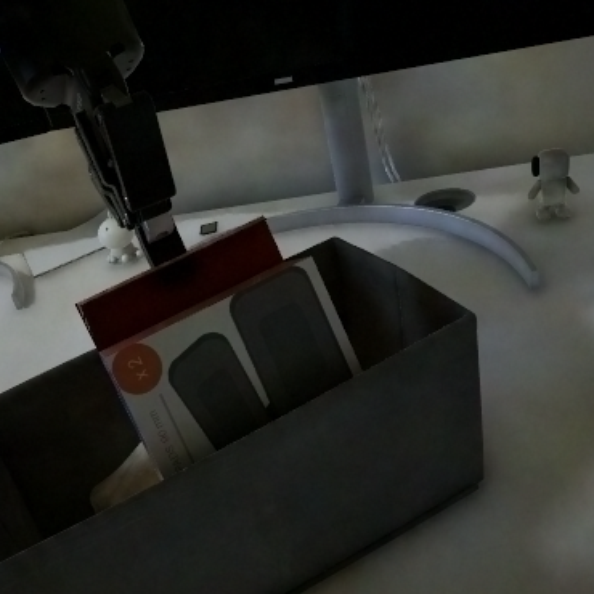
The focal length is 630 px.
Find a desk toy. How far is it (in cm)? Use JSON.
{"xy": [556, 166], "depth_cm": 61.8}
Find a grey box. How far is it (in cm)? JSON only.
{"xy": [262, 545], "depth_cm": 34.5}
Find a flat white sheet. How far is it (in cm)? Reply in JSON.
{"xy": [42, 252], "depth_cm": 94.3}
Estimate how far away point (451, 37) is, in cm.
53.2
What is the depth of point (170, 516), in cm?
30.7
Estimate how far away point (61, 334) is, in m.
0.725
